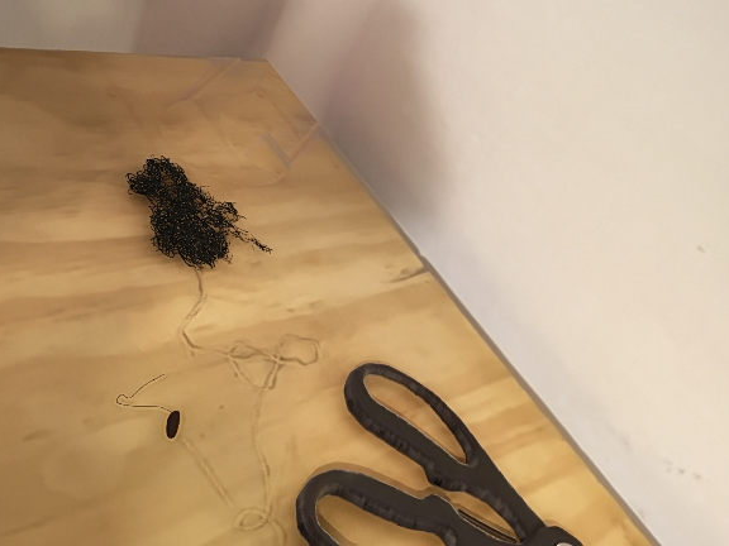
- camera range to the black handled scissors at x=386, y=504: 27.7 centimeters
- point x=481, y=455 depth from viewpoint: 31.6 centimeters
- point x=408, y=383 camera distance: 33.2 centimeters
